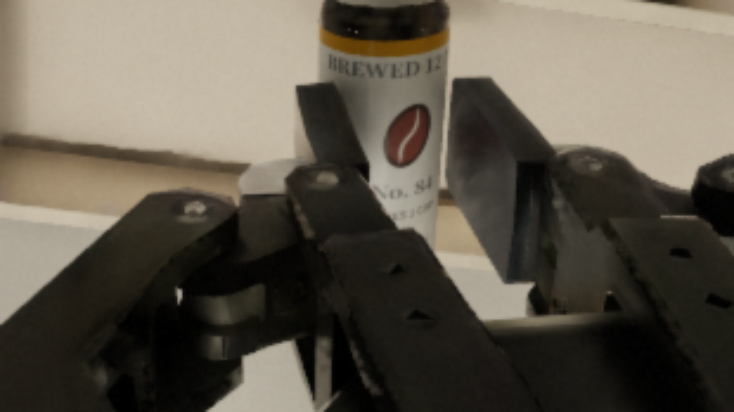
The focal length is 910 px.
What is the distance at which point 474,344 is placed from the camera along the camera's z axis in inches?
3.39

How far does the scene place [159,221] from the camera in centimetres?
11.3

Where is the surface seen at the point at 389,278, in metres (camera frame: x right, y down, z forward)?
(0.002, 0.007, 0.096)

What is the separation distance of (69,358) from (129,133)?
0.603 ft

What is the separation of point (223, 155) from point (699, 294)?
0.640 feet

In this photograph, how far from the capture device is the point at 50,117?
0.256m

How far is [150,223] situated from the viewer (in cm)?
11.2

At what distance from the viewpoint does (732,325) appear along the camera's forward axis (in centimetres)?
9.2

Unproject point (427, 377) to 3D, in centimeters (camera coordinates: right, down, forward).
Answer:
(0.5, 1.5, 8.2)

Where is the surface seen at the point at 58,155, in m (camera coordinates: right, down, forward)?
(-0.093, -0.015, 0.264)

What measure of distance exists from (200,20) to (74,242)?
9.3cm

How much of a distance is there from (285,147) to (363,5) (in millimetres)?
123

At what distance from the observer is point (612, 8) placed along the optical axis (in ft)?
0.767

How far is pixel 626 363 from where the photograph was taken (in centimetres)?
9.7

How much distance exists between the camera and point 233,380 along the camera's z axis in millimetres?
124

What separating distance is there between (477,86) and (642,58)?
0.413 feet

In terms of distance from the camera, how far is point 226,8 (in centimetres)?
24.3
